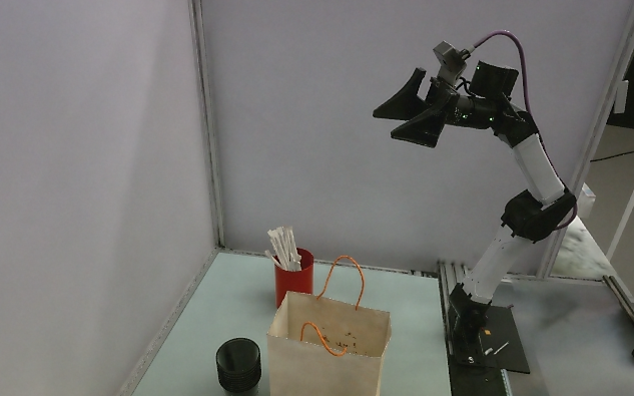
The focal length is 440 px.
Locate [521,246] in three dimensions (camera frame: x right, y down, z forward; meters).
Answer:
(0.452, 0.106, 0.972)

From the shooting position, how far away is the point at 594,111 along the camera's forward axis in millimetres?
1108

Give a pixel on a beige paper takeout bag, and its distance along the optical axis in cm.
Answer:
(298,364), 80.1 cm

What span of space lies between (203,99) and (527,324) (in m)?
1.10

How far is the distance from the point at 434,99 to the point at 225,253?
92.4 cm

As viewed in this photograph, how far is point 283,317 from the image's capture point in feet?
2.91

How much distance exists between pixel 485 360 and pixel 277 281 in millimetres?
552

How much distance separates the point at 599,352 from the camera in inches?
43.86

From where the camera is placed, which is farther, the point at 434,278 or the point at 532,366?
the point at 434,278

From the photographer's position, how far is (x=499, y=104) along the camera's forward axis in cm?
81.8

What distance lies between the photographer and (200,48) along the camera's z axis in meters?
1.18

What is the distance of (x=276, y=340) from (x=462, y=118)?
1.710 ft

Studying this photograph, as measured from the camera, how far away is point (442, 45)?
753 millimetres

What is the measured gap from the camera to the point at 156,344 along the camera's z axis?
111.8cm

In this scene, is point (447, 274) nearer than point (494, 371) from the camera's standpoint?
No

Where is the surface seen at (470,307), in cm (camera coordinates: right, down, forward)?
(36.4, 26.0, 104.4)

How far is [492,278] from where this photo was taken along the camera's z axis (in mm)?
1018

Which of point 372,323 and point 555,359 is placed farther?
point 555,359
